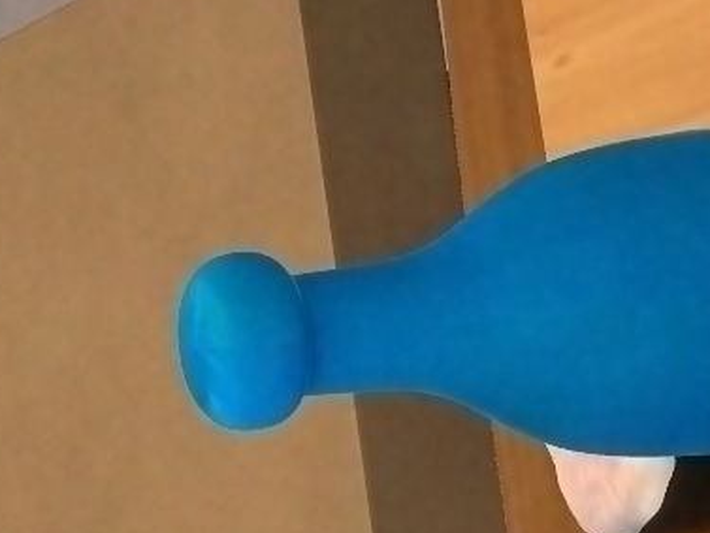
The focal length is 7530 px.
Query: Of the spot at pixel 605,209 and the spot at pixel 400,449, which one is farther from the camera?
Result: The spot at pixel 400,449 is deeper.
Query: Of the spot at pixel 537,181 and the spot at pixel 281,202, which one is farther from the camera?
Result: The spot at pixel 281,202 is deeper.
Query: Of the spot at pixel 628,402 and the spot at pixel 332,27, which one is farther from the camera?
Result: The spot at pixel 332,27 is deeper.
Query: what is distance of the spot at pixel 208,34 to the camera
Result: It's about 108.4 cm away.
